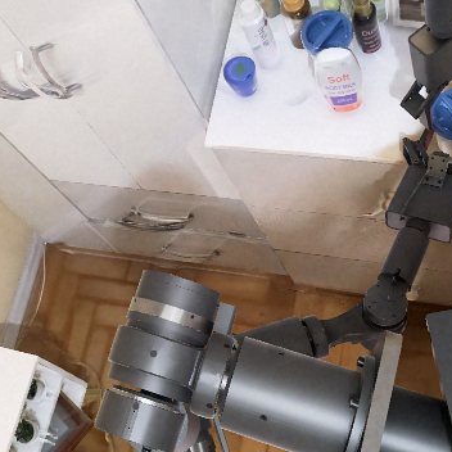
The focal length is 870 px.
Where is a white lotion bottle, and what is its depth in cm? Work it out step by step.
Pixel: (348, 77)
Endpoints: (315, 80), (363, 80)
Size in pixels = 363 - 315 = 48 px
Real size ≈ 7.6 cm
Distance = focal length × real size / size in pixels = 870 × 7.6 / 48 = 137.8 cm
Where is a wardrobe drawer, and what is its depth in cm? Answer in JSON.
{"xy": [257, 247], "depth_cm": 213.9}
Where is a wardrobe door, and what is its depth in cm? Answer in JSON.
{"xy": [34, 117], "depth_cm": 176.1}
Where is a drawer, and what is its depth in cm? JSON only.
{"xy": [352, 177], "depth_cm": 153.9}
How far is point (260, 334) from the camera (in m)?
1.194
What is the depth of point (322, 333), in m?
1.189
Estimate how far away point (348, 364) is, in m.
2.257
